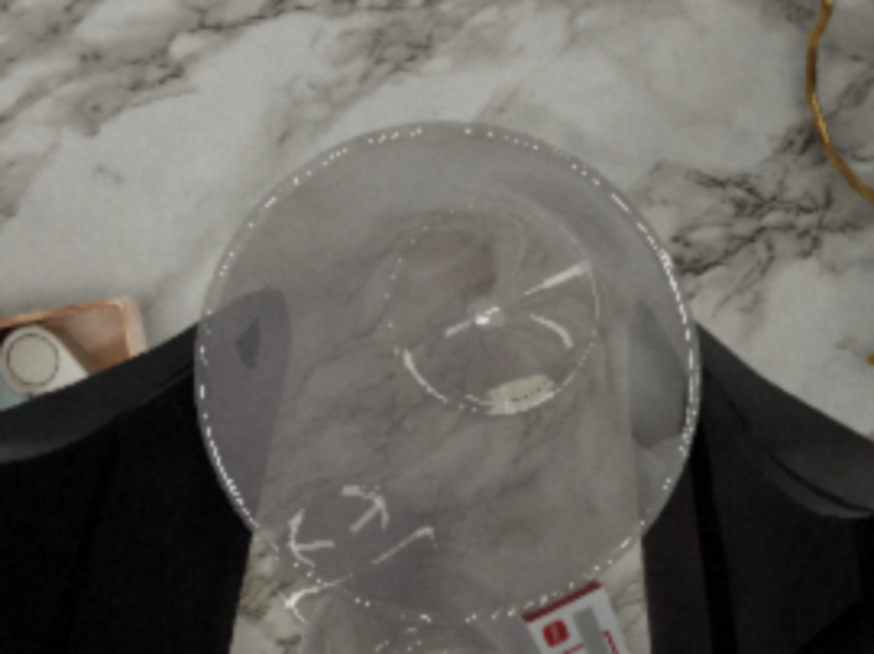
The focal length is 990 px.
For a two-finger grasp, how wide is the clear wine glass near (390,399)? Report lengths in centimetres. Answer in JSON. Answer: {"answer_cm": 5.3}
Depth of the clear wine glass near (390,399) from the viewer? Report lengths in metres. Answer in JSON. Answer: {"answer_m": 0.180}
